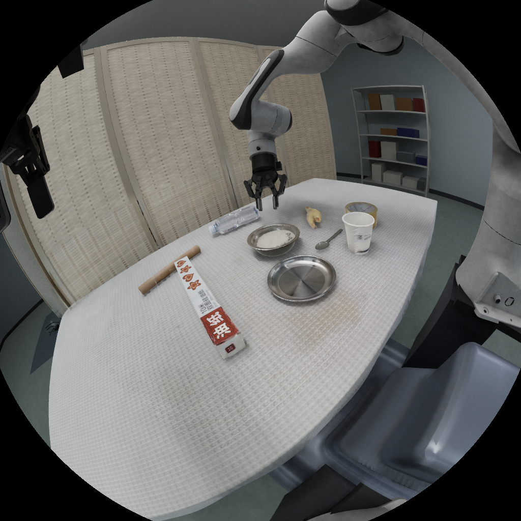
Input: How wide should I open the fingers to get around the metal bowl seen at column 265, row 252?
(1) 12.8 cm
(2) 18.1 cm
(3) 25.7 cm
(4) 9.0 cm
Output: 1
Input: Seen from the camera, which is farther off, the steel plate seen at column 289, row 280 or the metal bowl seen at column 265, row 252?
(1) the steel plate
(2) the metal bowl
Output: 2
Input: Give me the depth of the brown rolling pin seen at column 148, row 283.
(1) 47.2 cm
(2) 27.9 cm
(3) 79.8 cm
(4) 135.0 cm
Output: 1
Input: What's farther from the viewpoint: the white paper cup seen at column 357, row 228 or the clear plastic bottle seen at column 244, row 214?
(1) the clear plastic bottle
(2) the white paper cup
Output: 1
